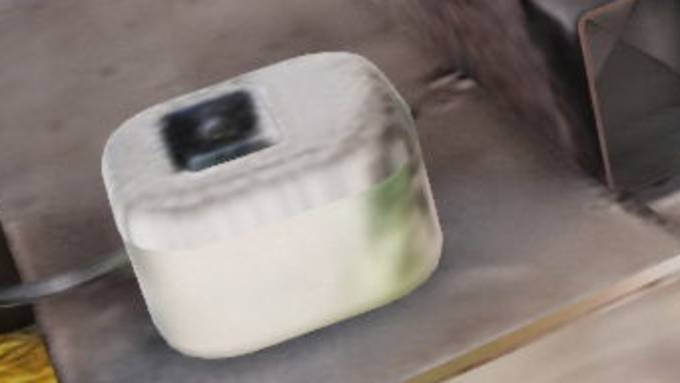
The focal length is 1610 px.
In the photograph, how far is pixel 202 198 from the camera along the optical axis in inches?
11.39

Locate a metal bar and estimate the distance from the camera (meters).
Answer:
(571, 34), 0.313 meters

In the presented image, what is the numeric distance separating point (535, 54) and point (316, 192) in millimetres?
70

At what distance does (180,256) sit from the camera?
29.2cm

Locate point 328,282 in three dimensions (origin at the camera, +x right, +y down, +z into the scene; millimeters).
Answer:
(-2, 17, 299)

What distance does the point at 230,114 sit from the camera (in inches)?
12.25

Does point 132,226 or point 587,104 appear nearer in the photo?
point 132,226

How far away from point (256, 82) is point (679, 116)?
93 mm

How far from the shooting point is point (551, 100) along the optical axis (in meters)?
0.337

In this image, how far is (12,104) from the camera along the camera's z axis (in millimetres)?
437

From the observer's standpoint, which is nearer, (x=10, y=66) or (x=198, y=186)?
(x=198, y=186)

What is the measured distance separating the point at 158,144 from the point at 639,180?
98mm

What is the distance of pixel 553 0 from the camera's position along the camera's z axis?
31.7 cm

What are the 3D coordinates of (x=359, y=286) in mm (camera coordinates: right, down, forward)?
(4, 18, 301)

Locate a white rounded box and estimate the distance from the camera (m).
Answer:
[258,200], 0.289 m

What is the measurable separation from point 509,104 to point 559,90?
3.4 centimetres

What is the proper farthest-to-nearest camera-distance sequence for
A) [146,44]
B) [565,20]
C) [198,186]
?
[146,44] > [565,20] > [198,186]

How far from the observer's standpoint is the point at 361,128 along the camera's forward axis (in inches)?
11.65

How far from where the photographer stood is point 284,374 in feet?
0.981
